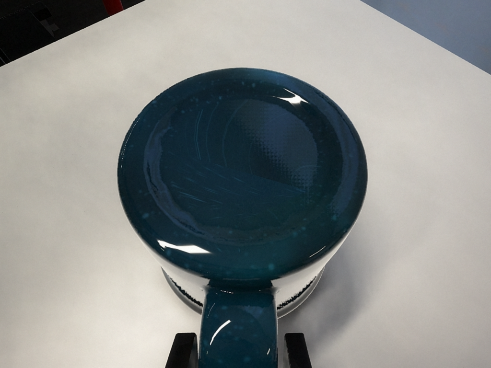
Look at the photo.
How far forward along the gripper's pointing direction does the dark mug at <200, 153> sit relative to the gripper's fingertips?
(A) 6.6cm
(B) 2.5cm
(C) 4.1cm
(B)
Does the direction the gripper faces take it within 4.3cm of the surface at <113, 292>?
(A) Yes
(B) No
(B)
how far should the hand go to the side and up or down to be in front of the dark mug
(A) left 1.5cm and down 7.0cm
(B) left 1.5cm and up 7.0cm
(B)
How far away does the surface at <66, 288> sit from the point where this was shot?
(A) 6.6cm
(B) 9.3cm
(C) 18.5cm
(D) 13.1cm
(C)
In which lateral direction, left or right, does the surface at <399, 122> sit relative to the gripper?
(A) right
(B) left
(A)
Is the surface at <66, 288> to the gripper's left or to its right?
(A) left
(B) right
(A)
